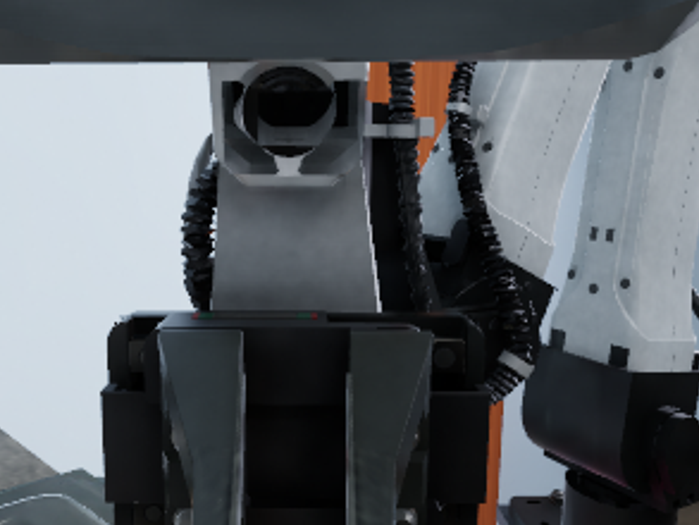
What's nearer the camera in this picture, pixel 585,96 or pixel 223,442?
Pixel 223,442.
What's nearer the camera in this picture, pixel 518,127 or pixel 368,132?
Pixel 368,132.
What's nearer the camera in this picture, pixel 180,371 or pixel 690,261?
Pixel 180,371.
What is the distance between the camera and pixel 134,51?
~2 centimetres.
